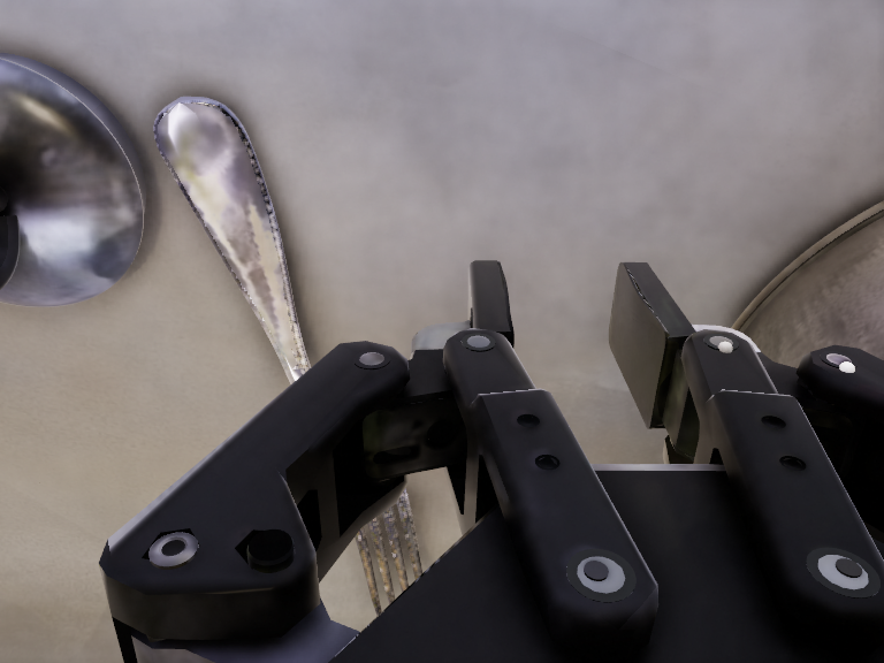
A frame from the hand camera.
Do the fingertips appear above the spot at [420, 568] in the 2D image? Yes.
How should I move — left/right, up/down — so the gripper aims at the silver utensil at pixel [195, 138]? 9.4 cm to the left / 2.6 cm up.
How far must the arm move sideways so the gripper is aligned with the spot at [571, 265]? 1.6 cm to the right.
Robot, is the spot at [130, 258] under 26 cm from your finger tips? Yes.
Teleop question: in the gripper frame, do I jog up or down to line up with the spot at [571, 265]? Down.
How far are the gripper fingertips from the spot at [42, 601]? 27.1 cm.
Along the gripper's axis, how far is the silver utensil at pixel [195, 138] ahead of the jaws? 5.0 cm.
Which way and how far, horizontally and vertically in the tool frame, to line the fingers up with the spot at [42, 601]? 19.5 cm to the left / 17.4 cm down.
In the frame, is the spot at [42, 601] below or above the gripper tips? Below.
